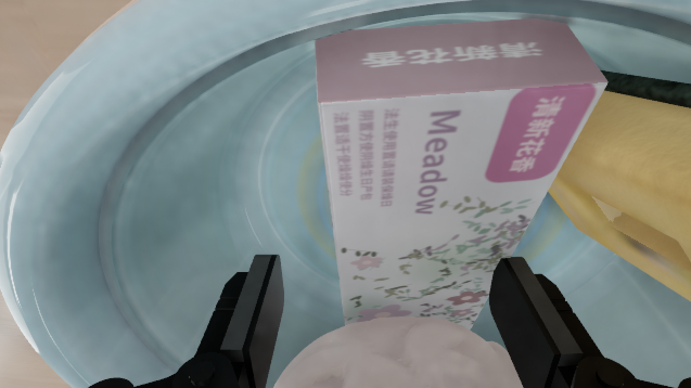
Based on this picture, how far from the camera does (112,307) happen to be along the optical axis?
0.138 meters

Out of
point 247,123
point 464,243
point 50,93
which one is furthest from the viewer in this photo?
point 247,123

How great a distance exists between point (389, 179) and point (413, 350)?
0.225ft

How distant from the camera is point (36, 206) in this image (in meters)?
0.083

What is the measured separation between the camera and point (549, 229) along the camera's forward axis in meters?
0.171

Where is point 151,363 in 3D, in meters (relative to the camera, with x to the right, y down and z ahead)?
(-0.070, 0.061, 0.158)

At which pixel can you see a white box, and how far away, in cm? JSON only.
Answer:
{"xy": [502, 127], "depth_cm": 7.9}

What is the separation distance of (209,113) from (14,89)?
0.342 feet

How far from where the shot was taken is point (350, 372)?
131 mm

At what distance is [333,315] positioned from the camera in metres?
0.215

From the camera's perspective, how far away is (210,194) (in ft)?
0.520

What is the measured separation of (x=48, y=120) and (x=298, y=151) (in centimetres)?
9.8

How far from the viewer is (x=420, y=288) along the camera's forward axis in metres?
0.137

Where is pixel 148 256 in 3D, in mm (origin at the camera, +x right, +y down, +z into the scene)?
(-63, 20, 140)

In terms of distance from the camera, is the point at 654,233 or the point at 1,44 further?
the point at 1,44

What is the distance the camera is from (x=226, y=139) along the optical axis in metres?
0.145

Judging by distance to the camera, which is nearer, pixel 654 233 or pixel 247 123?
pixel 654 233

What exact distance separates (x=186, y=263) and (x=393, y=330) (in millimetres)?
79
